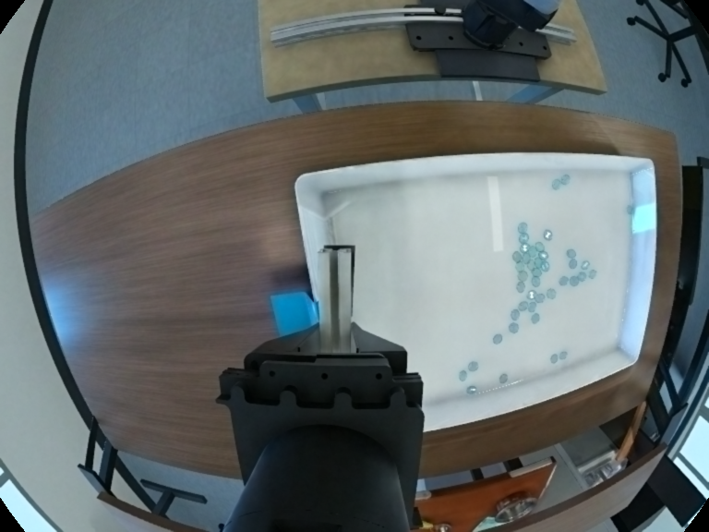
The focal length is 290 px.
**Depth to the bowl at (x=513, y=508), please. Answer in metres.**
0.429 m.

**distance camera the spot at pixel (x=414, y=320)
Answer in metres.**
0.264 m.

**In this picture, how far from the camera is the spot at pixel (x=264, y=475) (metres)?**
0.069 m.

